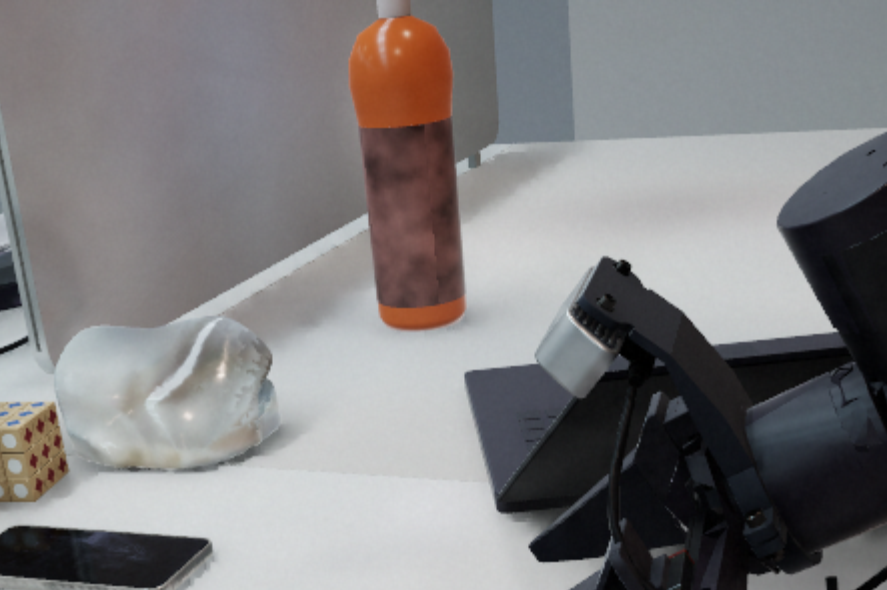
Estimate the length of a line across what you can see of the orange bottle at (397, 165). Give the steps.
Physical span ≈ 8.6 cm
Edge pixels: (362, 168), (456, 162)
Span in pixels = √((456 - 362)² + (168 - 162)²) = 94 px
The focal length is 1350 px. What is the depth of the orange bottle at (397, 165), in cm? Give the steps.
Depth = focal length × physical span / span in pixels = 1350 × 8.6 / 94 = 123.5 cm
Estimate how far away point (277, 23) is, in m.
1.483
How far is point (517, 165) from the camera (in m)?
2.077
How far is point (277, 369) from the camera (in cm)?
122.5
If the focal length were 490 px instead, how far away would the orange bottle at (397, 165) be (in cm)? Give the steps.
Depth = focal length × physical span / span in pixels = 490 × 8.6 / 94 = 44.8 cm
